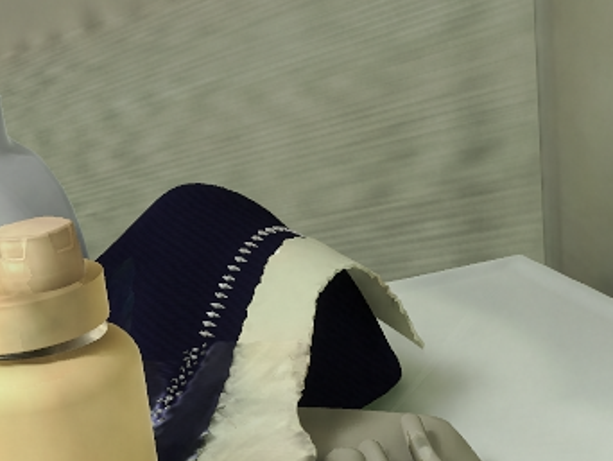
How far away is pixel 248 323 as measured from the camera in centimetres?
77.5

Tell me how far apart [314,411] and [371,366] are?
133 millimetres

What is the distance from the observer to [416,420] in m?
0.752

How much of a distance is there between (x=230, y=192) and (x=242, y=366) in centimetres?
20.3

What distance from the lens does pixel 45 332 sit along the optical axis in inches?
20.10

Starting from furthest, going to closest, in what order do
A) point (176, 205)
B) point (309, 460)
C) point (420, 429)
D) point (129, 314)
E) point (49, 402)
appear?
point (176, 205) > point (129, 314) > point (420, 429) > point (309, 460) > point (49, 402)

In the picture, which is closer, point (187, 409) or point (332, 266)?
point (187, 409)

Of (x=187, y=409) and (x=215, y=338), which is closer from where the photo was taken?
(x=187, y=409)

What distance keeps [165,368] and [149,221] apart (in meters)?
0.154

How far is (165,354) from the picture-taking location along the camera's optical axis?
29.61 inches

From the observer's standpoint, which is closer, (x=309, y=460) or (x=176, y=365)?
(x=309, y=460)

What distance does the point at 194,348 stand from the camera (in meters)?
0.760

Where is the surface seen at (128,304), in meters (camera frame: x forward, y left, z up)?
(0.806, 0.120, -0.050)

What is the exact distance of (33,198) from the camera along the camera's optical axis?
86.6 cm

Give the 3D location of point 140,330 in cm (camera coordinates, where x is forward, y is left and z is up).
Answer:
(76.8, 10.6, -6.4)

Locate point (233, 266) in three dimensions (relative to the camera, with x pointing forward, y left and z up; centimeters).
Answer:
(82.5, 5.0, -2.5)

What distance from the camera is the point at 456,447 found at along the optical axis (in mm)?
770

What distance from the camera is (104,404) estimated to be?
1.710 ft

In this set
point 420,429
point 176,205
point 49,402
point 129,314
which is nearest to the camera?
point 49,402

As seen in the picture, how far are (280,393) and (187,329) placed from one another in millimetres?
80

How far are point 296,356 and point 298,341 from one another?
1.0 centimetres

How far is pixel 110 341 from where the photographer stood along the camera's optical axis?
1.765ft
